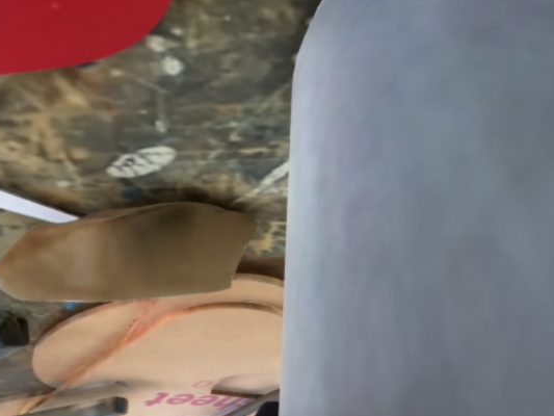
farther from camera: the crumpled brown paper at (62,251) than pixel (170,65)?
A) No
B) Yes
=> B
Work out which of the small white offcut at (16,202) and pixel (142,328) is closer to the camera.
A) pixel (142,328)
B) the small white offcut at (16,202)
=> B
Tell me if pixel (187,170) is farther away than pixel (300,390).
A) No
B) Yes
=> B
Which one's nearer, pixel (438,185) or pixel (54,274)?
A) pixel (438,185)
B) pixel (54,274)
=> A
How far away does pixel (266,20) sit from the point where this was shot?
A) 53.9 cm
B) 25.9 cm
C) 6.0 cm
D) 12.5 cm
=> D
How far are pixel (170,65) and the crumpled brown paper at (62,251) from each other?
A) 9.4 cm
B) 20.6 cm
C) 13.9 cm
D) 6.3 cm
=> D
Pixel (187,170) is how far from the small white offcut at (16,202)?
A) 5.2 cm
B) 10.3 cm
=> A
